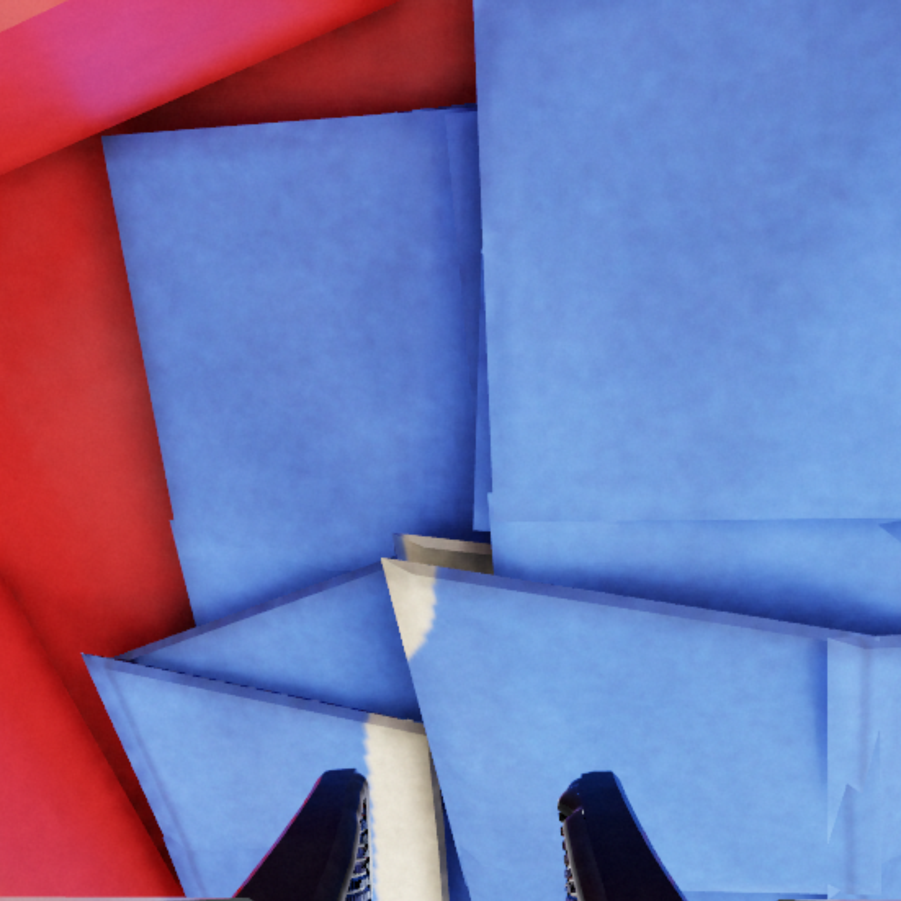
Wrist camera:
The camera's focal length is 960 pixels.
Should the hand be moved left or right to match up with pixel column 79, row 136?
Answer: left
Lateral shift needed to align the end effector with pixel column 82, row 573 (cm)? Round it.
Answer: left by 9 cm
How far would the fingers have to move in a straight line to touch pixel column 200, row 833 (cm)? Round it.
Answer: 11 cm
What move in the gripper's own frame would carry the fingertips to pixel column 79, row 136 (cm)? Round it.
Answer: left by 8 cm; up by 8 cm; forward by 9 cm
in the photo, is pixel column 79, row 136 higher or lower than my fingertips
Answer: higher
